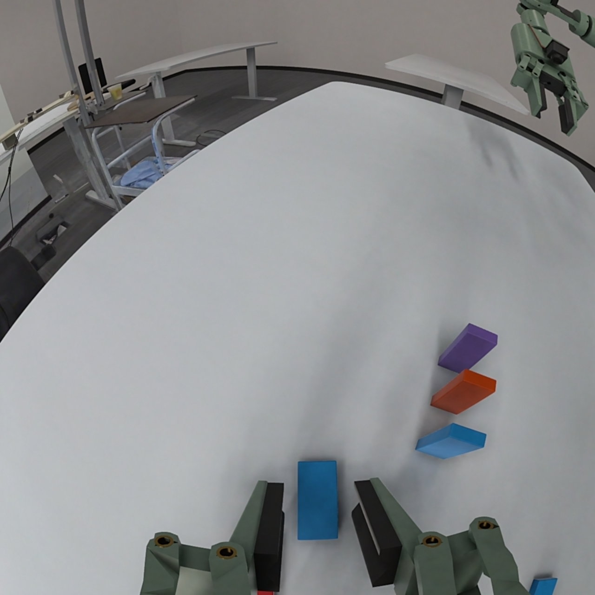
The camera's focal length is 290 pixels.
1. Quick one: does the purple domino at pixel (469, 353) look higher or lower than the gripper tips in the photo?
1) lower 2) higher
2
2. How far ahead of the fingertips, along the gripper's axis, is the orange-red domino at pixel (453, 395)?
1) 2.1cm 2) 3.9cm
1
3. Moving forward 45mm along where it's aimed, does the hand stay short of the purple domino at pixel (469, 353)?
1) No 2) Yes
1
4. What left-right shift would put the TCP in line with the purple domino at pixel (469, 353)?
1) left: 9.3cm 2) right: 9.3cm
2
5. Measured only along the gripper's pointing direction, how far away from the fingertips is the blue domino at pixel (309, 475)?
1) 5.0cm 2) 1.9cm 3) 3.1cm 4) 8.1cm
2
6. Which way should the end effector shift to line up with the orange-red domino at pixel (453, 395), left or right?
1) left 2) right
2
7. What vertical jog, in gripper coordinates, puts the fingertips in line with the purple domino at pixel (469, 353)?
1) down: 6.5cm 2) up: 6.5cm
2
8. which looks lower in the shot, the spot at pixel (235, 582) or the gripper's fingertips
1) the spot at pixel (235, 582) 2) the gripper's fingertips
1
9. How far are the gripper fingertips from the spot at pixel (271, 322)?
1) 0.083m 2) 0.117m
2
